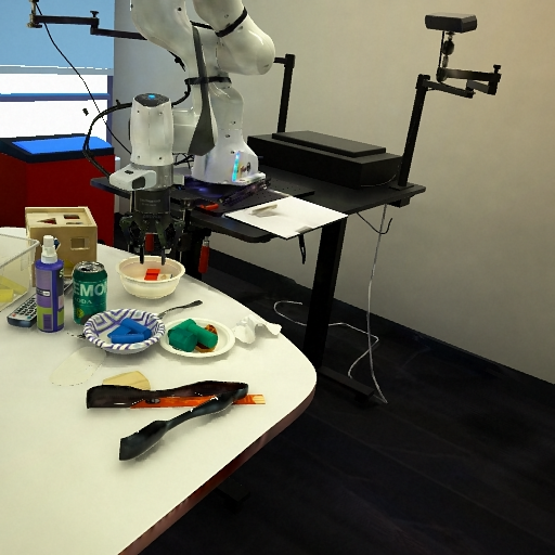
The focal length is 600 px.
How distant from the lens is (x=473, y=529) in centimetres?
183.9

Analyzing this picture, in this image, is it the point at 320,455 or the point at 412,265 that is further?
the point at 412,265

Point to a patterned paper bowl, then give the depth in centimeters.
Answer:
(93, 331), 113.2 centimeters

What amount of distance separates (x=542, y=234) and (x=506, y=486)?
1000 mm

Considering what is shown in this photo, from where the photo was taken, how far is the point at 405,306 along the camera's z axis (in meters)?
2.85

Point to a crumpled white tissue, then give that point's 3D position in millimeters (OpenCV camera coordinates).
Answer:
(246, 327), at (-64, 104, 1228)

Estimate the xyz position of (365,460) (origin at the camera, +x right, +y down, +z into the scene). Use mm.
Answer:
(309, 638, 2080)

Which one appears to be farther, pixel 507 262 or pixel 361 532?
pixel 507 262

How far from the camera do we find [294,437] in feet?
7.05

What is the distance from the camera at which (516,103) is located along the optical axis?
2.34 m

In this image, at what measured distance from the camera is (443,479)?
6.679 ft

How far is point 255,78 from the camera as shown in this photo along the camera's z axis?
9.930 ft

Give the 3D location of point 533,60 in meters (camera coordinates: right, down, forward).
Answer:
(0.976, -0.827, 2.266)

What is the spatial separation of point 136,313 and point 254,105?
211.3cm

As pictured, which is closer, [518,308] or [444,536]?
[444,536]

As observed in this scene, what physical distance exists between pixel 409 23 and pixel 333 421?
167.0cm

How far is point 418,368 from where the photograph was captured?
2724 mm

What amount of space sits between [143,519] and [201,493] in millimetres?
98

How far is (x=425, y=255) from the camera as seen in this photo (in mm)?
2722

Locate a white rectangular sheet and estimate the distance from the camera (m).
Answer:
[296, 210], 1.595 m

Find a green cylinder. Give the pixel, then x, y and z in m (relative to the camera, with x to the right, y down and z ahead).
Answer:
[209,340], at (-0.129, 0.121, 1.133)
